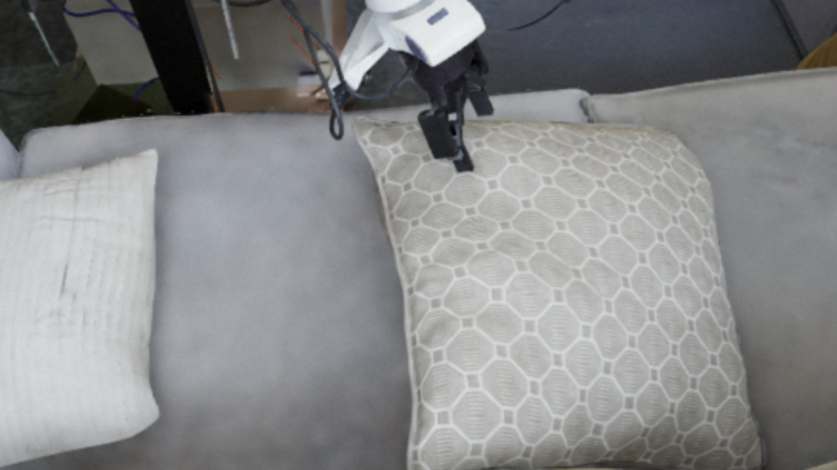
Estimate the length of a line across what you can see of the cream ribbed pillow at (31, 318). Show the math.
True size ≈ 35.1 cm
Edges: (30, 177), (32, 459)
Apparent size = √((32 − 30)² + (459 − 177)²) = 282 px
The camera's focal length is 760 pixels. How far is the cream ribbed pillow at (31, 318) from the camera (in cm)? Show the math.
Distance = focal length × true size / apparent size = 760 × 35.1 / 282 = 94.6 cm
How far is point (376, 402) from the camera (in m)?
0.951
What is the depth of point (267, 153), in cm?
113.1
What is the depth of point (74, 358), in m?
0.865
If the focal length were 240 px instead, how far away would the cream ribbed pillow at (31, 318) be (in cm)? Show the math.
Distance = focal length × true size / apparent size = 240 × 35.1 / 282 = 29.9 cm
